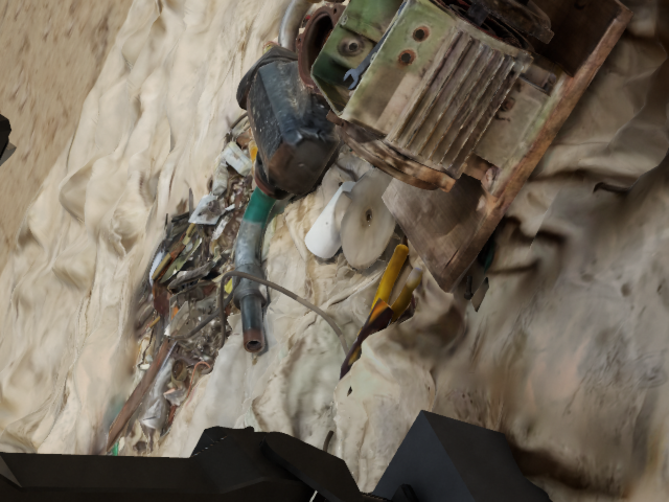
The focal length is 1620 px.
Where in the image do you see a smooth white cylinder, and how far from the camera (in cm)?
(324,236), 153.3 cm

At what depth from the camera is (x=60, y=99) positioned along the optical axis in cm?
242.8

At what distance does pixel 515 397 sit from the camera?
1172 millimetres

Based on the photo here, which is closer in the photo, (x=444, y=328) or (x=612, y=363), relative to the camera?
(x=612, y=363)

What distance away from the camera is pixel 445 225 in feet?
4.34

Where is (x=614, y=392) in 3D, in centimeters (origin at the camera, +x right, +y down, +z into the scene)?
(18.7, 9.5, 108.4)

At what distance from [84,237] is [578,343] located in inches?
45.32

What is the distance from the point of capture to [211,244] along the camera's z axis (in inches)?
69.83

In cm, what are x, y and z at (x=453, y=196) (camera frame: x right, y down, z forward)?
(9.7, -4.5, 132.9)

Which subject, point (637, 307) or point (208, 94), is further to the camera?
point (208, 94)

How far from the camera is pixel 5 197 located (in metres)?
2.53

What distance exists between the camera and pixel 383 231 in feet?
4.76

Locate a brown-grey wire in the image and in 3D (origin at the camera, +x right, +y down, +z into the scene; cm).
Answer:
(298, 297), at (-3.3, 4.3, 149.2)

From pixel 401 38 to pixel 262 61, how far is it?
497 millimetres

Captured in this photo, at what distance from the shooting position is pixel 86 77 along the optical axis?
7.704 feet

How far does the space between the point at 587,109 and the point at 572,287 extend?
0.16 m

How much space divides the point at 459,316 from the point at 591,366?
0.21 metres

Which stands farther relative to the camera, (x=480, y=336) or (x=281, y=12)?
(x=281, y=12)

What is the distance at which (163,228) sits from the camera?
1.92 m
